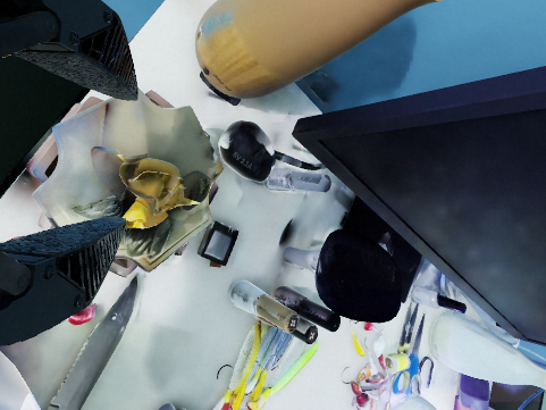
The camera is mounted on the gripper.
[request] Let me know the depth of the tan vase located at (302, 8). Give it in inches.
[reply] 9.3 in.
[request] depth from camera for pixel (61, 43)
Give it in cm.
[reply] 10.5 cm.
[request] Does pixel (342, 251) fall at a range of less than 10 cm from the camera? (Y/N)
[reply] N.
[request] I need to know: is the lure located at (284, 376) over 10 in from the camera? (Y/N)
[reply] Y.
